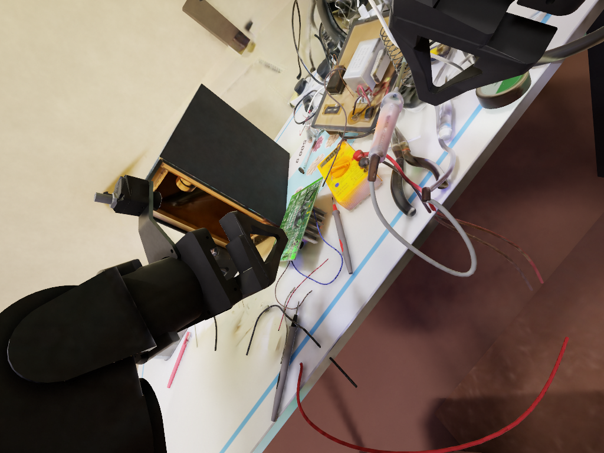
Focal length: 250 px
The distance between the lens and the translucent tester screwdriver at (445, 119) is 13.3 inches.
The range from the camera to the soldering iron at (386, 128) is 11.5 inches.
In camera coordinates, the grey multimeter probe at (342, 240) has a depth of 15.2 inches.
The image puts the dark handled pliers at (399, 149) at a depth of 15.1 inches.
